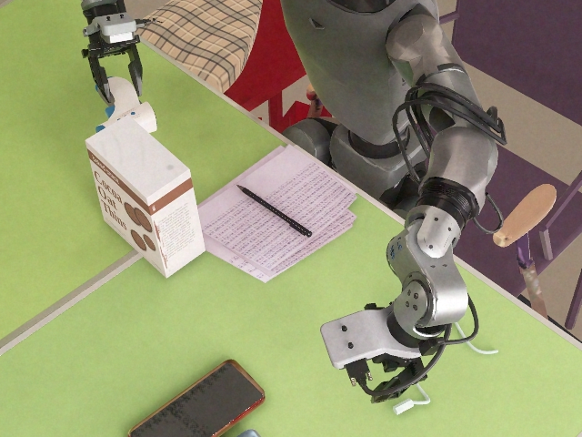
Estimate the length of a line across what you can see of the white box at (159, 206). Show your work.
Physical size ≈ 22.3 cm
Edges: (86, 139), (205, 249)
Size in pixels = √((205 - 86)² + (249 - 139)²) = 162 px
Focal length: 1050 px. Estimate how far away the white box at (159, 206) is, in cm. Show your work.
Distance = focal length · physical size / size in pixels = 1050 · 22.3 / 162 = 144.5 cm
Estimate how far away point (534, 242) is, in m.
1.895
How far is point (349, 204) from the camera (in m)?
1.517
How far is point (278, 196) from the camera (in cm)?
153.3
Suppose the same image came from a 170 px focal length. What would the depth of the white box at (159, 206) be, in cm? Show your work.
Distance = focal length · physical size / size in pixels = 170 · 22.3 / 162 = 23.4 cm
